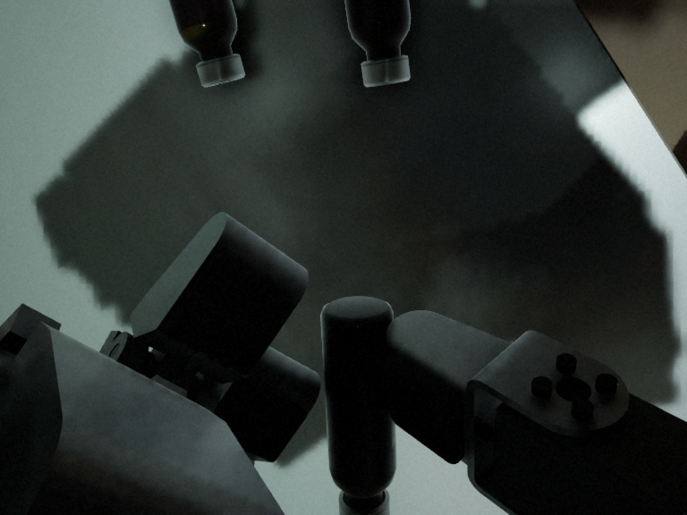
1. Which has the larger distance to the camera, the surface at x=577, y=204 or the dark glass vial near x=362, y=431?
The farther one is the surface at x=577, y=204.
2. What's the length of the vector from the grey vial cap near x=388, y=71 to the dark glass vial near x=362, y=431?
I get 9.8 cm.
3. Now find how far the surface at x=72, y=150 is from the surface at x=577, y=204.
17.3 cm
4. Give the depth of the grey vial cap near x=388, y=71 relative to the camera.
That's 17.4 cm.
